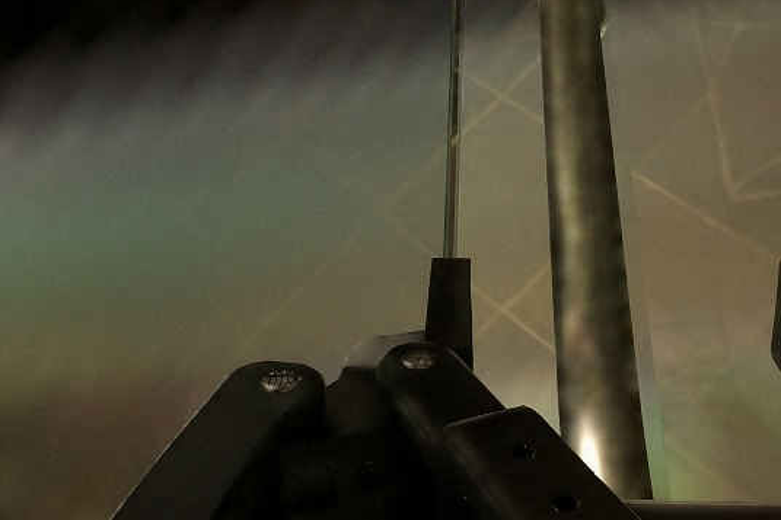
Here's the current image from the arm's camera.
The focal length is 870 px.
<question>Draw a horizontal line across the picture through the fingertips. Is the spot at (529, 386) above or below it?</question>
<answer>below</answer>
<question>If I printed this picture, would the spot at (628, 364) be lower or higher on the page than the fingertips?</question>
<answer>lower</answer>
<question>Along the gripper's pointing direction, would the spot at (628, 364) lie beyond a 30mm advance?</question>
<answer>no</answer>
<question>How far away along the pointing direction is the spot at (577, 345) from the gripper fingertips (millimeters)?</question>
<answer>19mm</answer>
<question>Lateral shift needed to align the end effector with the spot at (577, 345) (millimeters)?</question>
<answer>4mm to the left</answer>
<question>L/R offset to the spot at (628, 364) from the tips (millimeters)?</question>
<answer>7mm to the right</answer>
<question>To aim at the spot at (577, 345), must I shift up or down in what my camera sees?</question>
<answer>down</answer>
